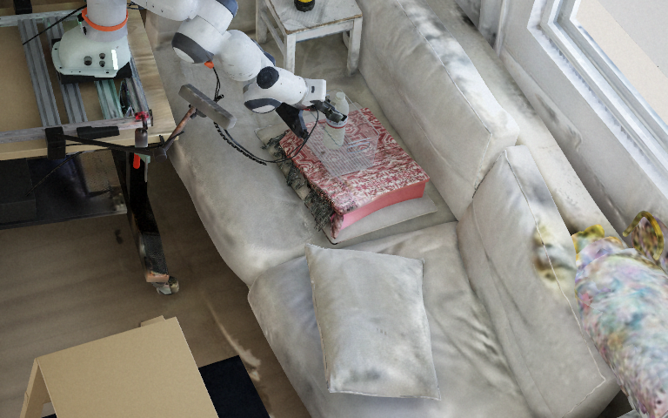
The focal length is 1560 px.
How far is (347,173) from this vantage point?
475.8 cm

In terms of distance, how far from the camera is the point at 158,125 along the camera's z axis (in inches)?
176.12

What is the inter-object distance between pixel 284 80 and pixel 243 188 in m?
0.445

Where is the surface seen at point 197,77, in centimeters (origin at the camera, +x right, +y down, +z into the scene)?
(-44.3, -42.9, 509.1)

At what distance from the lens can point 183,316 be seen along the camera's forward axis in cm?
496.5

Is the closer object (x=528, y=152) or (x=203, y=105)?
(x=203, y=105)

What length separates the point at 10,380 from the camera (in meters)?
4.719

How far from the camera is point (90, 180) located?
5.088m

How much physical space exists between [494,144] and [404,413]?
859 millimetres

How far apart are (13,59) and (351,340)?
1.297 metres

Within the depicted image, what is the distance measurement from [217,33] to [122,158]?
42.19 inches

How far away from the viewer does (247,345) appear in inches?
193.77

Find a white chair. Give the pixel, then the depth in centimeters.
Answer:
[303,24], 496.8 centimeters

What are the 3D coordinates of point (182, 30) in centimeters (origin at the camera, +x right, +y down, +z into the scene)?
(-40.9, -47.9, 421.3)

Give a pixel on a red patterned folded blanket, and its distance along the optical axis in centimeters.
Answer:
[355,199], 466.1 centimeters

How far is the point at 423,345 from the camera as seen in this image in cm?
436.9

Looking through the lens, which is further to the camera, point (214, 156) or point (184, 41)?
point (214, 156)

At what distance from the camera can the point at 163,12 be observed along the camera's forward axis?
418.9cm

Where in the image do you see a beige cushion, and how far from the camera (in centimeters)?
[384, 215], 475.8 centimeters

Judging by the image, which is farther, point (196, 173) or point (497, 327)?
point (196, 173)

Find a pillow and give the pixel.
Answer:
(381, 345)
